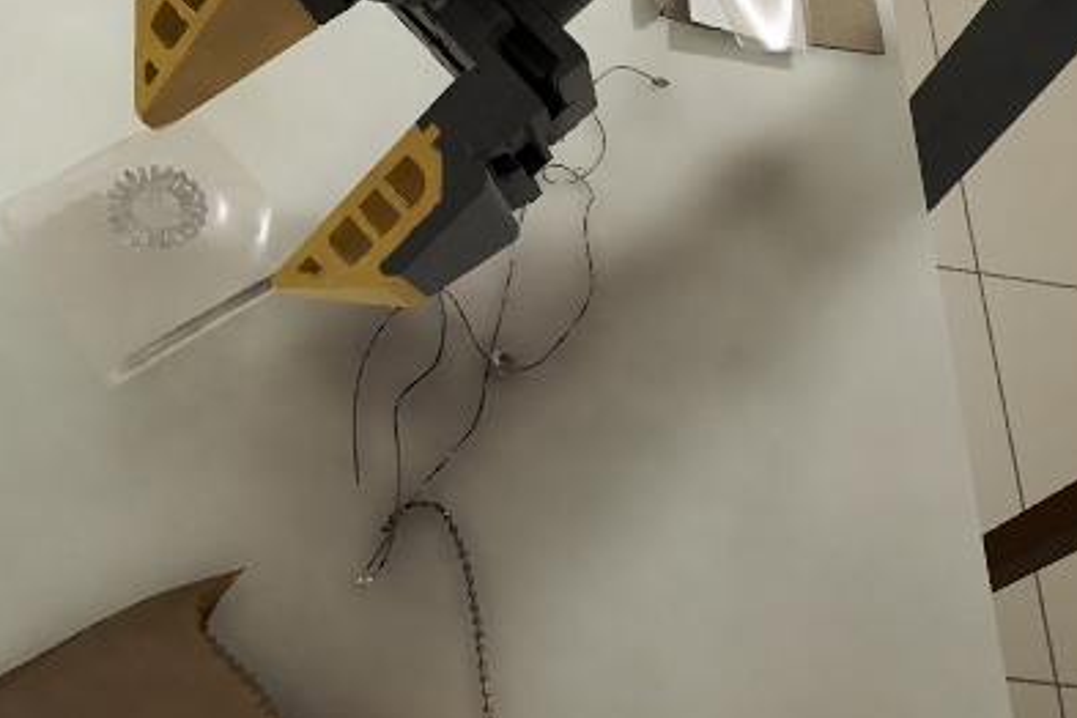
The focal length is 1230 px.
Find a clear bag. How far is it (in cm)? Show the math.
Pixel: (149, 215)
Edge pixels: (49, 299), (252, 178)
Span in pixels = sqrt((252 - 49)**2 + (299 - 178)**2) = 236 px
Real span ~ 6.7 cm
Distance from the camera = focal length * real span / span in pixels = 1230 * 6.7 / 236 = 34.9 cm
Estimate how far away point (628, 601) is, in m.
0.363
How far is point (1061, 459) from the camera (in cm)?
128.6
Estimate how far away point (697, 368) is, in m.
0.408
